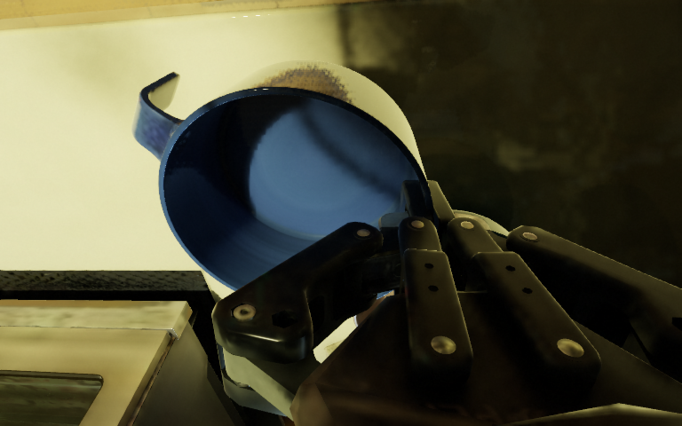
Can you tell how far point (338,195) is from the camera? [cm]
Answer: around 20.5 cm
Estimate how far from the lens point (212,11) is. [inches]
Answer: around 8.4 in
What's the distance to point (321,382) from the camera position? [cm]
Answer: around 8.0 cm
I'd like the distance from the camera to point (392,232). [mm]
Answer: around 139 mm
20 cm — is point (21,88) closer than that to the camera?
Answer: no
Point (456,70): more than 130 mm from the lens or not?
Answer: yes
